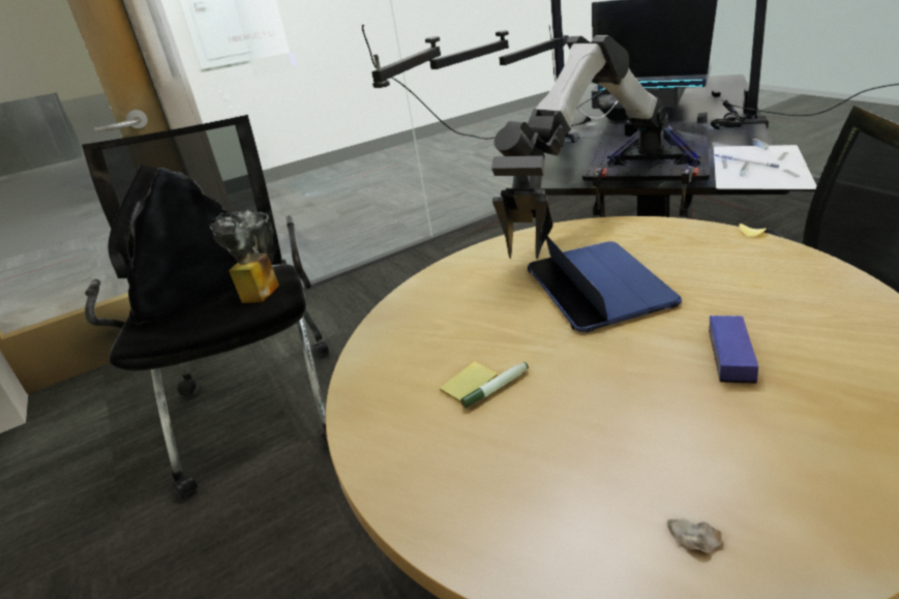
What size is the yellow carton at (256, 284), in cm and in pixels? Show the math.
Physical size ≈ 11.9 cm
Edges: (248, 262), (263, 301)
Apparent size = √((263 − 248)² + (301 − 262)²) = 42 px
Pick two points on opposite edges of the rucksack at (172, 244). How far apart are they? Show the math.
Physical size ≈ 41.3 cm
Edges: (146, 165), (192, 305)
Apparent size = √((192 − 146)² + (305 − 165)²) = 147 px
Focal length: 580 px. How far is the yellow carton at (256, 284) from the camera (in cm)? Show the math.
Depth = focal length × physical size ÷ apparent size = 580 × 11.9 ÷ 42 = 164.3 cm
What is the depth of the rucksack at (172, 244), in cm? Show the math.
Depth = focal length × physical size ÷ apparent size = 580 × 41.3 ÷ 147 = 163.0 cm
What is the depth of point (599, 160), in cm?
155.1
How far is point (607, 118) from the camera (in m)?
1.959
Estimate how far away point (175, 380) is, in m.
2.169
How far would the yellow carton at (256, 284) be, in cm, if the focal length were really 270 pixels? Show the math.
Depth = focal length × physical size ÷ apparent size = 270 × 11.9 ÷ 42 = 76.5 cm
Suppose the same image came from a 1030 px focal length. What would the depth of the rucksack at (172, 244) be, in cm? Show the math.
Depth = focal length × physical size ÷ apparent size = 1030 × 41.3 ÷ 147 = 289.4 cm
